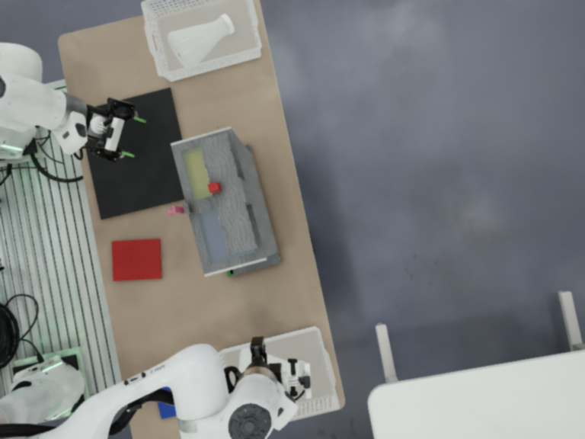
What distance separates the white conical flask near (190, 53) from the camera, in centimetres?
110cm.

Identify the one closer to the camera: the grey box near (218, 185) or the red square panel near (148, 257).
The grey box.

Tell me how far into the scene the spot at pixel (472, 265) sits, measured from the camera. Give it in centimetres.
201cm.

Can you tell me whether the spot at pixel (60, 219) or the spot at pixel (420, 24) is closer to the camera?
The spot at pixel (60, 219).

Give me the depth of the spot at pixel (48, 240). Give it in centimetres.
135cm.

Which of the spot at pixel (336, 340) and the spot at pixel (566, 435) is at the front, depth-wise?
The spot at pixel (566, 435).

